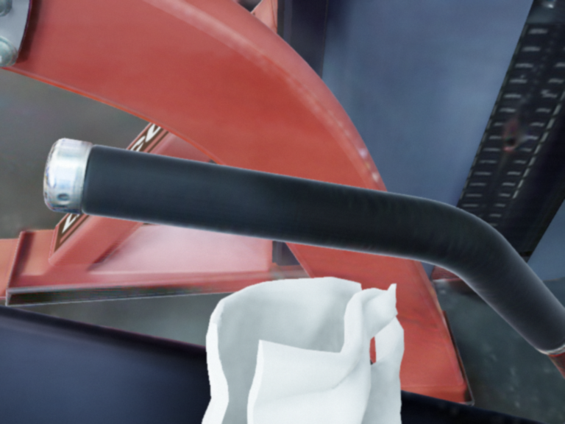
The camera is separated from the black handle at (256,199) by 12 inches.
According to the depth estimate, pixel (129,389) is 10 inches from the camera.
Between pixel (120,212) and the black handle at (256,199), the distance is 3 inches.
